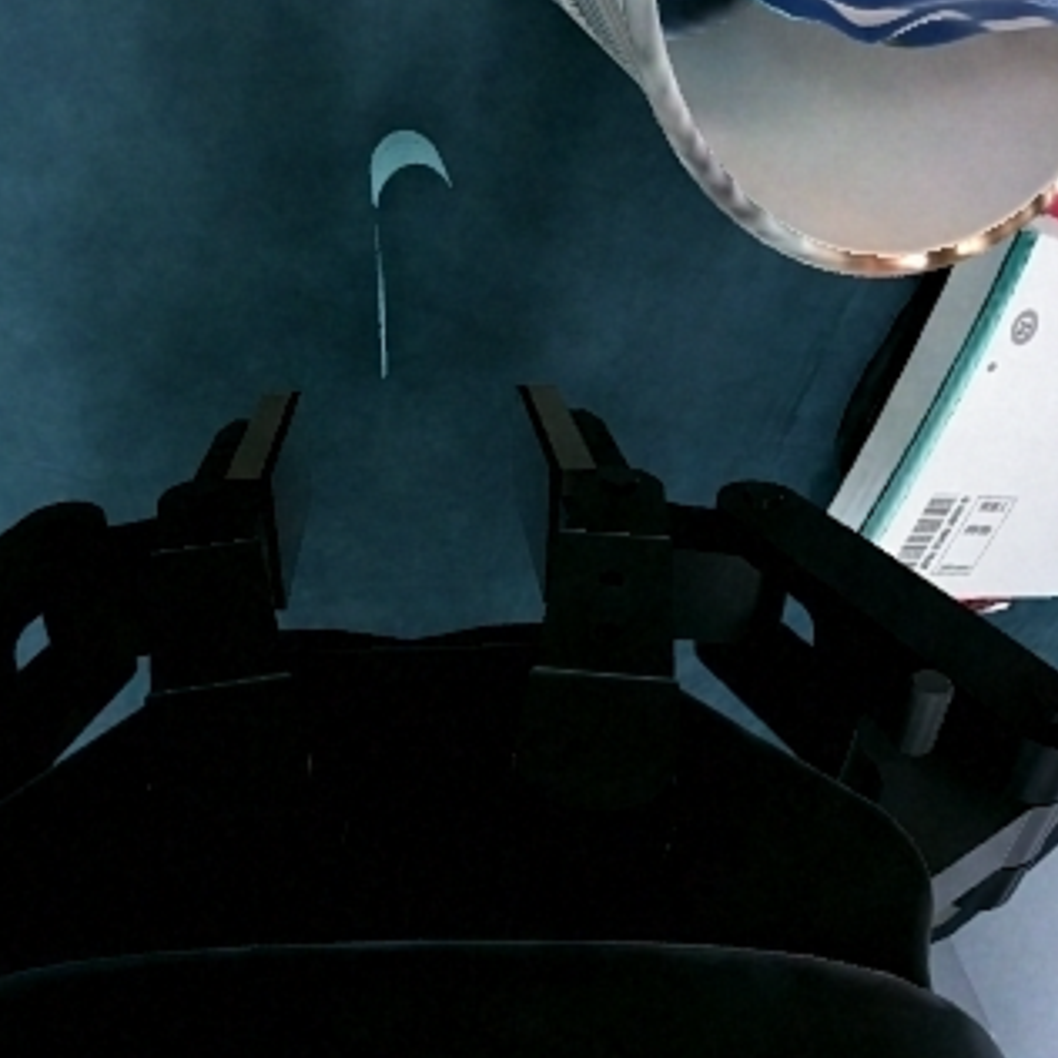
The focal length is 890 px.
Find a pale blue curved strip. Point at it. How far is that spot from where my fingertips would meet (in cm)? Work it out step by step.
Where the fingertips would meet: pixel (410, 451), depth ≈ 15.4 cm
Pale blue curved strip: pixel (386, 155), depth ≈ 15.3 cm
Ahead = object depth - fingertip depth = 15.3 - 15.4 = -0.1 cm
Right of the fingertips ≈ -0.4 cm
Down from the fingertips ≈ -5.2 cm
Straight-line distance = √(ahead² + right² + down²) = √((-0.1)² + (-0.4)² + (-5.2)²) = 5.2 cm
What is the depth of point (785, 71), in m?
0.131
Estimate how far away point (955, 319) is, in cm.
18.5
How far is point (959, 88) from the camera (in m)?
0.106
